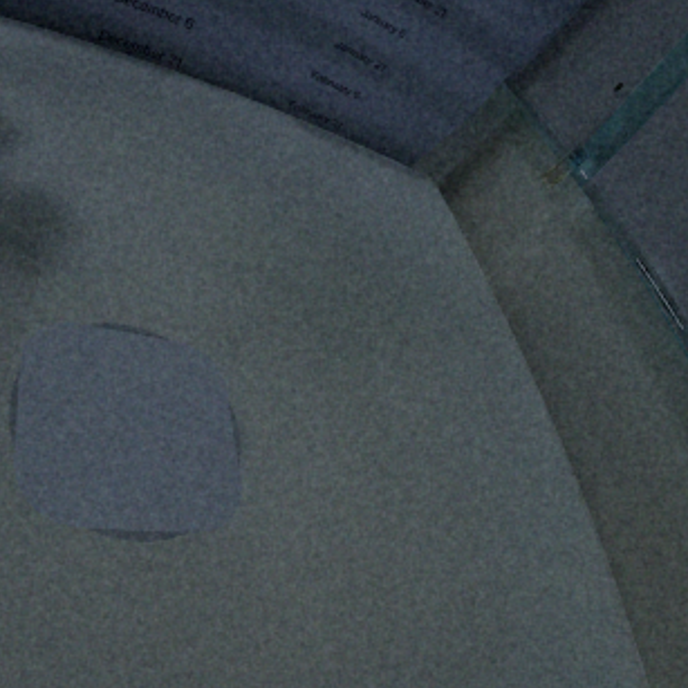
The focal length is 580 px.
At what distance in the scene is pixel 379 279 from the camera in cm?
50.2

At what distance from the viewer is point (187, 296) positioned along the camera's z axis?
35.6cm

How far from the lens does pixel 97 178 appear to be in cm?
36.9

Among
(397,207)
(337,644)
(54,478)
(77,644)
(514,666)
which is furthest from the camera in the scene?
(397,207)

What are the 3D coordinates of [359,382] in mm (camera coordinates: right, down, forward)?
(11, 27, 406)

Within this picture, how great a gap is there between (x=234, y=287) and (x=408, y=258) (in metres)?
0.22

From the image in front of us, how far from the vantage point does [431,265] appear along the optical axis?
0.58 meters

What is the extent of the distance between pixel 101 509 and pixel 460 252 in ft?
1.64

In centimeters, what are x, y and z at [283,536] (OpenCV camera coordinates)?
(-3.1, 10.3, 29.5)

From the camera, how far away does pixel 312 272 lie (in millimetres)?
450

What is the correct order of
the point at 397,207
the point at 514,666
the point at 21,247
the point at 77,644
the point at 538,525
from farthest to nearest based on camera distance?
1. the point at 397,207
2. the point at 538,525
3. the point at 514,666
4. the point at 21,247
5. the point at 77,644

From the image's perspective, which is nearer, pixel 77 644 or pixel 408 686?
pixel 77 644

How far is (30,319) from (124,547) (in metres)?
0.13

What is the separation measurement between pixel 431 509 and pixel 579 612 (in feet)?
0.55

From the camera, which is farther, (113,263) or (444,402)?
(444,402)

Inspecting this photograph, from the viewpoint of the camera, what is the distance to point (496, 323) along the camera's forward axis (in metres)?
0.59

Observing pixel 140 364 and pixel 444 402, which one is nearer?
pixel 140 364

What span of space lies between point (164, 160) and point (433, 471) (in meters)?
0.31

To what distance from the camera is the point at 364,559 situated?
0.32 m

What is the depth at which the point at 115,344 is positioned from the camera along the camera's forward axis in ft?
0.99

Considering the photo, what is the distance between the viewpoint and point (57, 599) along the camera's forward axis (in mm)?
207

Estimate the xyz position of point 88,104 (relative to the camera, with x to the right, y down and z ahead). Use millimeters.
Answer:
(-208, -198, 412)

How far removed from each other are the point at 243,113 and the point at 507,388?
1.233 feet
